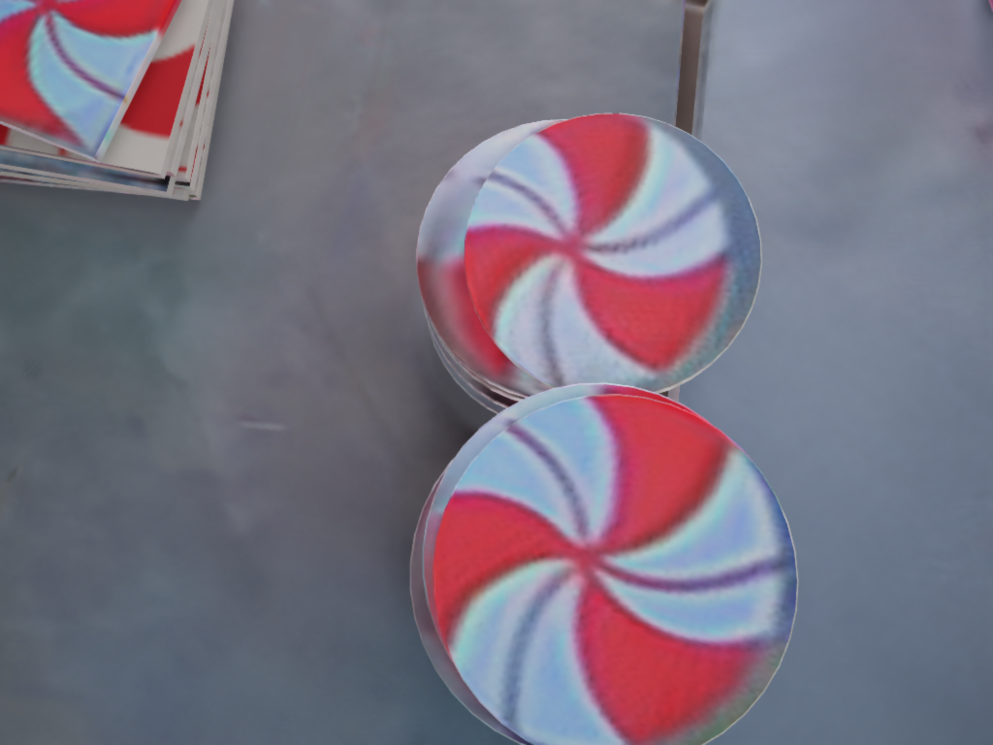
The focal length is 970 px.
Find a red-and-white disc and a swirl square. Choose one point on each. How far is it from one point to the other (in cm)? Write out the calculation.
Red-and-white disc: pixel (606, 629), depth ~ 26.0 cm
Swirl square: pixel (151, 128), depth ~ 38.2 cm
Difference across the image ~ 23.4 cm
Depth difference = 38.2 - 26.0 = 12.2 cm
Straight-line distance = sqrt(difference across the image**2 + depth difference**2) = sqrt(23.4**2 + 12.2**2) = 26.4 cm
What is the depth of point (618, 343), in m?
0.316
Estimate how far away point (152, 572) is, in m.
0.386
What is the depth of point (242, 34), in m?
0.427
